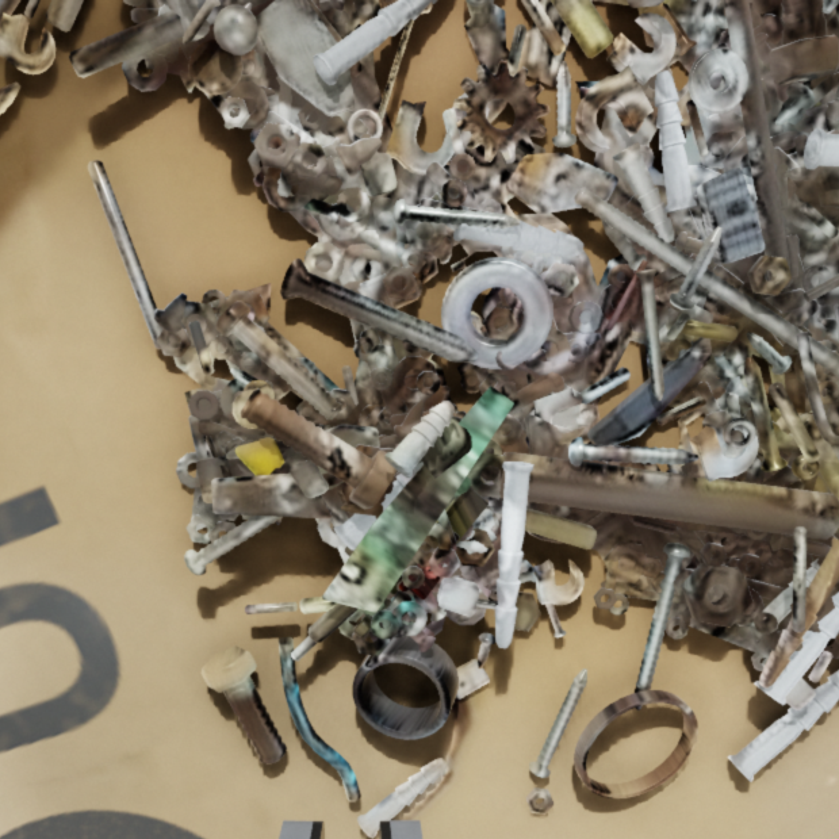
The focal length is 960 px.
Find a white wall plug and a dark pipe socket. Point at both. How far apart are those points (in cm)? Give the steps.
White wall plug: at (512, 533), depth ≈ 20.0 cm
Dark pipe socket: at (382, 712), depth ≈ 22.2 cm
Offset across the image ≈ 4.9 cm
Depth offset = 22.2 - 20.0 = 2.2 cm
Straight-line distance = √(offset across the image² + depth offset²) = √(4.9² + 2.2²) = 5.4 cm
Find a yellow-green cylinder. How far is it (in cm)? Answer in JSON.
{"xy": [583, 22], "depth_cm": 19.4}
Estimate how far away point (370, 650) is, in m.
0.212
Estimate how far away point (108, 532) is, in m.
0.220
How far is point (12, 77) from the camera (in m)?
0.198
